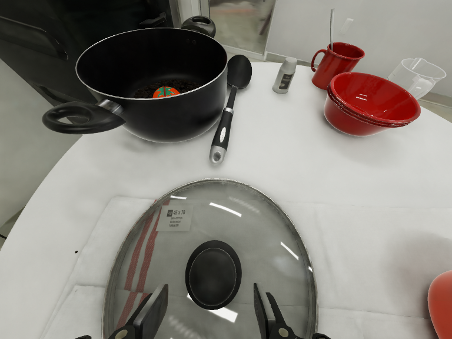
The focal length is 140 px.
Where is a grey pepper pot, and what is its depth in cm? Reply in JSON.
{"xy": [283, 83], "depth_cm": 35.5}
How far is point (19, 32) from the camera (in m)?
0.371
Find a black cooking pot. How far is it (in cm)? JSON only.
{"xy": [180, 51], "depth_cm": 33.2}
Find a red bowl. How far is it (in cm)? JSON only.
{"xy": [385, 105], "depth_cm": 31.0}
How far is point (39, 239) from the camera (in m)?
0.193
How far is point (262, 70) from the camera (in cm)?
43.6
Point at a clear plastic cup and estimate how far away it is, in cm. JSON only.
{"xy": [422, 79], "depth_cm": 28.4}
